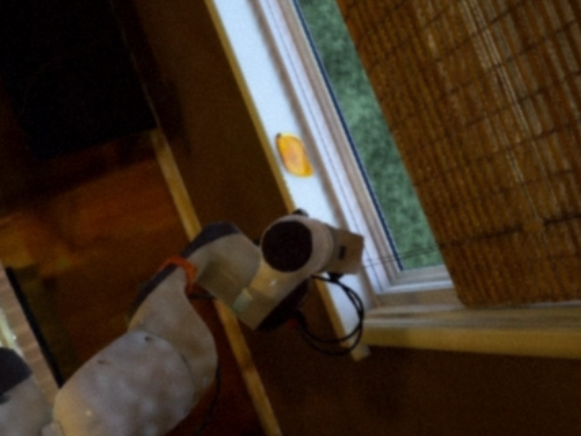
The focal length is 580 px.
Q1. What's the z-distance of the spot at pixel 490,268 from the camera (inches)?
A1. The spot at pixel 490,268 sits about 33.5 in away.

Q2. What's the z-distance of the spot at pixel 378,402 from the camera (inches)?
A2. The spot at pixel 378,402 sits about 50.6 in away.

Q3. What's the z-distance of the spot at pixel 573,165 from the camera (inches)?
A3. The spot at pixel 573,165 sits about 26.7 in away.

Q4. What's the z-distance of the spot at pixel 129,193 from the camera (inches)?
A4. The spot at pixel 129,193 sits about 82.0 in away.

